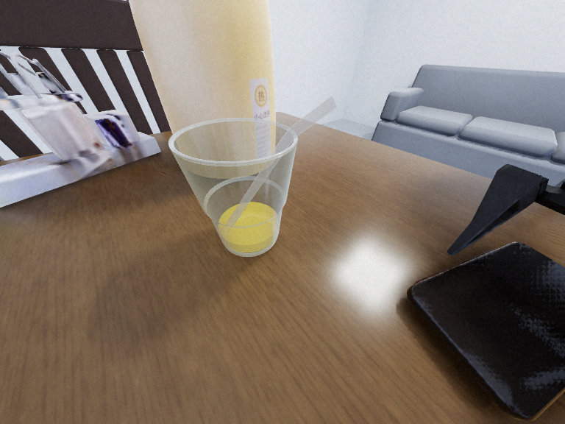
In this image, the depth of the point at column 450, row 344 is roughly 11.2 cm.
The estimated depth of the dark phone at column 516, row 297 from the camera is 13.3 cm.
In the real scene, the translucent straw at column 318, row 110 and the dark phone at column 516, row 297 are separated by 20.6 cm, point to point.
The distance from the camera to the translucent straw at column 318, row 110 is 10.0 cm.
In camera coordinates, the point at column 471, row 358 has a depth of 10.5 cm.
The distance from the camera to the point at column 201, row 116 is 20.8 cm.
